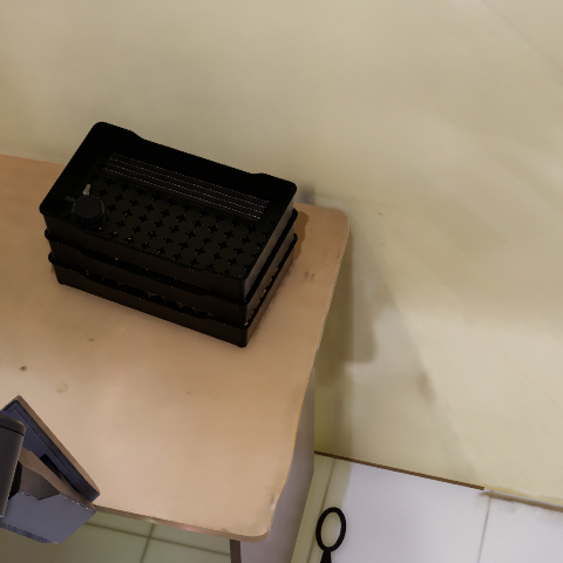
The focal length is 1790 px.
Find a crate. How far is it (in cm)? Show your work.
Pixel: (209, 173)
Endpoints: (62, 171), (275, 245)
Size in pixels = sqrt((275 - 62)^2 + (245 - 171)^2) = 225 px
Physical size ≈ 33.6 cm
Distance = focal length * physical size / size in pixels = 1790 * 33.6 / 225 = 267.3 cm
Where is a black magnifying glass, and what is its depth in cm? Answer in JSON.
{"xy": [325, 558], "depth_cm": 316.3}
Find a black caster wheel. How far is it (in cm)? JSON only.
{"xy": [88, 205], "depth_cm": 257.9}
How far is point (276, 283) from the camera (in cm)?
262.4
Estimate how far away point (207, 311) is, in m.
2.563
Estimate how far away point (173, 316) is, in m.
2.609
